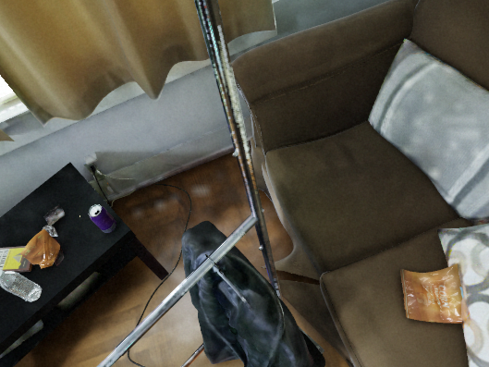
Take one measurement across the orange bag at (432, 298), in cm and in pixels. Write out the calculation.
Actual size ≈ 12.8 cm
Edge pixels: (430, 271), (435, 321)
Apparent size = √((435 - 430)² + (321 - 271)²) = 50 px
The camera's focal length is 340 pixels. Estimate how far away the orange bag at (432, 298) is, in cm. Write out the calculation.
Distance = focal length · actual size / apparent size = 340 · 12.8 / 50 = 87.0 cm
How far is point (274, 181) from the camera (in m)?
1.32
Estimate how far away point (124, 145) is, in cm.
178.3
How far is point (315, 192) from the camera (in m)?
1.20
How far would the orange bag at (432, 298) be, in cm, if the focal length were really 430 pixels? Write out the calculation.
Distance = focal length · actual size / apparent size = 430 · 12.8 / 50 = 110.1 cm
